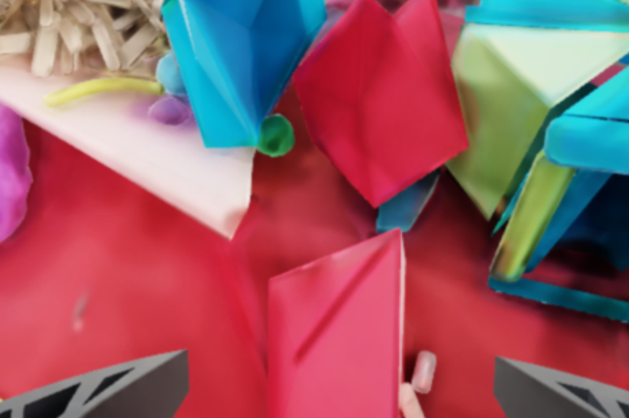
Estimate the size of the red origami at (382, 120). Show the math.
Physical size ≈ 8.6 cm
Edges: (355, 0), (399, 192)
Size in the image = √((399 − 355)² + (192 − 0)²) = 197 px
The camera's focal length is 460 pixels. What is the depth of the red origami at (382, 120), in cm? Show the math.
Distance from the camera = focal length × physical size ÷ size in the image = 460 × 8.6 ÷ 197 = 20.1 cm
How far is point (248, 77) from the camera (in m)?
0.232
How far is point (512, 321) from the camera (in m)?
0.210
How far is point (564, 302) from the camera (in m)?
0.207
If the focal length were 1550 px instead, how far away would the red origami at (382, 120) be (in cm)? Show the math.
Distance from the camera = focal length × physical size ÷ size in the image = 1550 × 8.6 ÷ 197 = 67.7 cm
